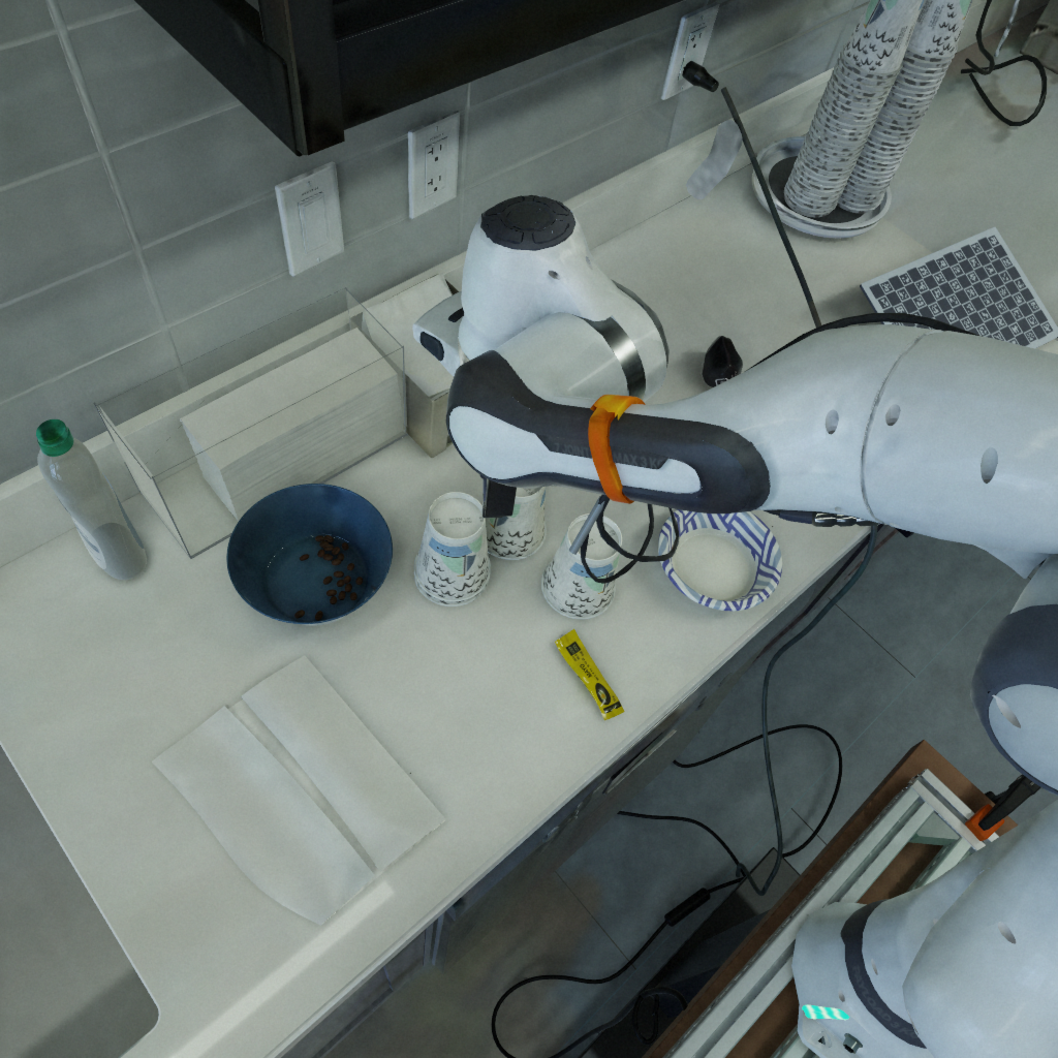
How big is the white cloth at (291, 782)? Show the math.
Physical size ~ 23.1 cm
Edge pixels: (229, 708), (373, 880)
Apparent size = sqrt((373 - 229)**2 + (880 - 708)**2) = 224 px
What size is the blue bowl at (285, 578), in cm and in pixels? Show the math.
Physical size ~ 17.6 cm
Edge pixels: (226, 554), (392, 554)
Apparent size = 392 - 226 = 166 px
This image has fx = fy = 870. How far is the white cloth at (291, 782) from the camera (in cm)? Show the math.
Distance from the camera = focal length * physical size / apparent size = 870 * 23.1 / 224 = 89.7 cm
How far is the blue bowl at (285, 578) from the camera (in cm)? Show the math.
Distance from the camera = focal length * physical size / apparent size = 870 * 17.6 / 166 = 92.2 cm
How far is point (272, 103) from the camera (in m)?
0.449
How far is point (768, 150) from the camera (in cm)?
148.0
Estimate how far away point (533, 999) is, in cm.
156.8
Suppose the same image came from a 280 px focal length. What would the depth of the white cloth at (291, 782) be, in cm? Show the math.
Distance from the camera = focal length * physical size / apparent size = 280 * 23.1 / 224 = 28.9 cm
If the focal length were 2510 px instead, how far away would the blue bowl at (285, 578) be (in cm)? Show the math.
Distance from the camera = focal length * physical size / apparent size = 2510 * 17.6 / 166 = 266.1 cm
